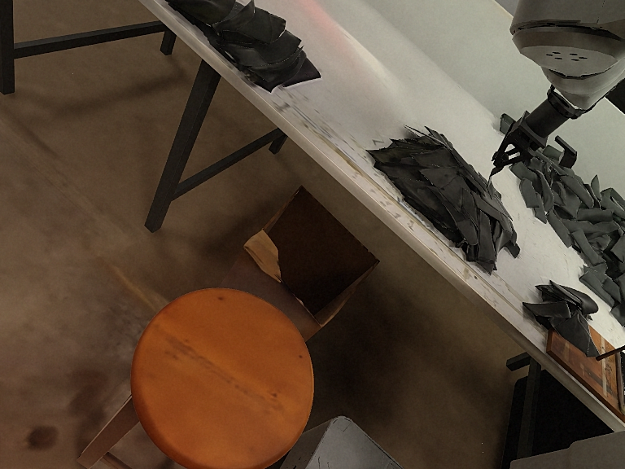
- Which is at a greater distance from the camera, the wooden board at column 598, row 381 or the round wooden stool at column 250, row 361?
[A] the round wooden stool
[B] the wooden board
- B
- Determine whether the spot at pixel column 290, row 437 is positioned at a distance of less than 10 in from the camera.
[A] No
[B] Yes
- A
- What's the distance between the wooden board at column 598, row 381 and the round wooden stool at column 250, row 361?
[A] 46.2 in
[B] 26.9 in
[C] 15.7 in
[D] 9.1 in
- B
- How much farther off is the spot at pixel column 342, row 457 than the spot at pixel column 281, row 418?
[A] 71.2 in
[B] 32.5 in
[C] 6.8 in
[D] 14.9 in
- D
- Range to the spot at pixel column 169, row 372?
[A] 14.6 in
[B] 5.5 in
[C] 9.0 in
[D] 23.7 in
- D
- Which of the spot at pixel column 547, row 199 or the spot at pixel column 268, row 330 is the shorter distance from the camera?
[A] the spot at pixel column 547, row 199
[B] the spot at pixel column 268, row 330
- B
